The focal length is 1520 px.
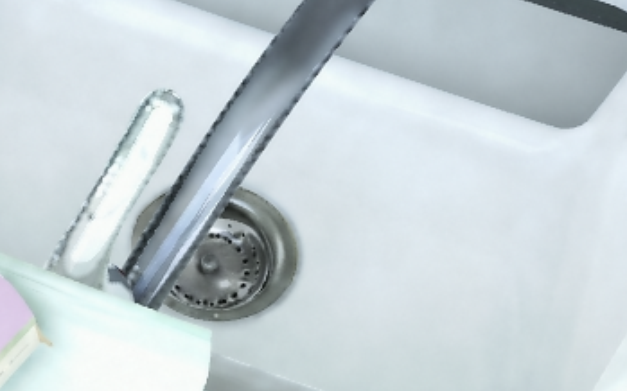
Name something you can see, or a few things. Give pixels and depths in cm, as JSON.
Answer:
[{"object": "faucet spout", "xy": [317, 26], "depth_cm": 71.1}, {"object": "tap handle", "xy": [137, 165], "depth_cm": 60.2}]

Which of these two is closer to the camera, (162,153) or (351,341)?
(162,153)

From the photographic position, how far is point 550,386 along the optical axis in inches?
38.03

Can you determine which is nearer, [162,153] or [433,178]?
[162,153]

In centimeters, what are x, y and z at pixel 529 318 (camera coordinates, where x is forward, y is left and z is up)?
(102.3, -14.4, -8.2)

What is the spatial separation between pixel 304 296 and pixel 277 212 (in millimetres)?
70

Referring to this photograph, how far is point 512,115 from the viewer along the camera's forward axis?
1.10m

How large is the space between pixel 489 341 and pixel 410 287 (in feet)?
0.21

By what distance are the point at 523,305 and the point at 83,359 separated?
1.991ft

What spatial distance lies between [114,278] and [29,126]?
45.6cm

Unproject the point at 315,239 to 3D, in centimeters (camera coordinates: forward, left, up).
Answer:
(105.2, -0.1, -3.0)

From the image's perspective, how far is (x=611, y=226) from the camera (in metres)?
0.99

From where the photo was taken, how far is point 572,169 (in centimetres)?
109.4

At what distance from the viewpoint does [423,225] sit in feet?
3.51

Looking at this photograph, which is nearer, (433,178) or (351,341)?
(351,341)

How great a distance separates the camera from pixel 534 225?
107.6 centimetres

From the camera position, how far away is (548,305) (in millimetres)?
1021

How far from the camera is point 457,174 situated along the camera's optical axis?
109.8cm
